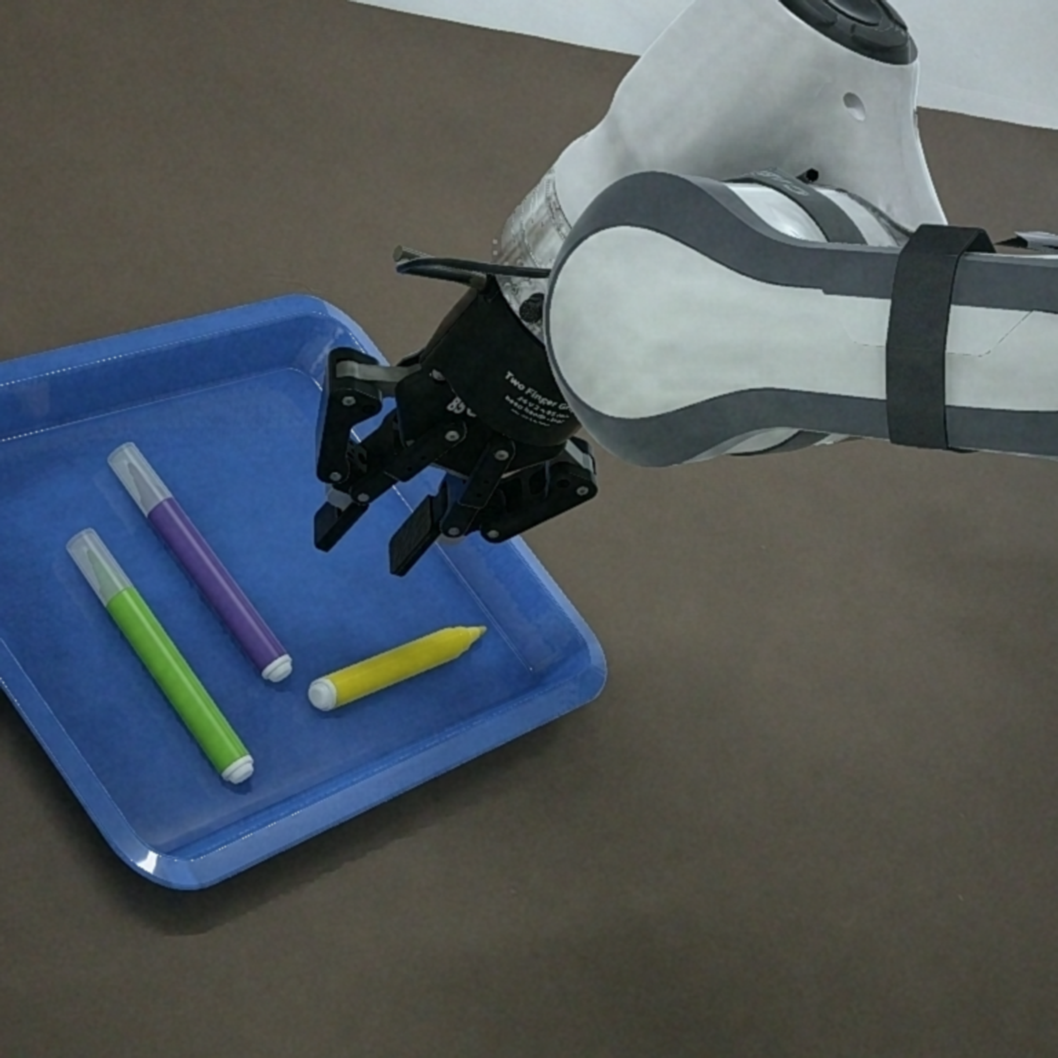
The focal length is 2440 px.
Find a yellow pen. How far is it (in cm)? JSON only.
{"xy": [367, 681], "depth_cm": 114.0}
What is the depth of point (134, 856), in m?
0.985
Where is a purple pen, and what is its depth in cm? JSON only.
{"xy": [175, 535], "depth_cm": 113.2}
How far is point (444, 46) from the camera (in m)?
1.570
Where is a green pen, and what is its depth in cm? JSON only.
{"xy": [153, 641], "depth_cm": 107.8}
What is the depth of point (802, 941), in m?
1.226
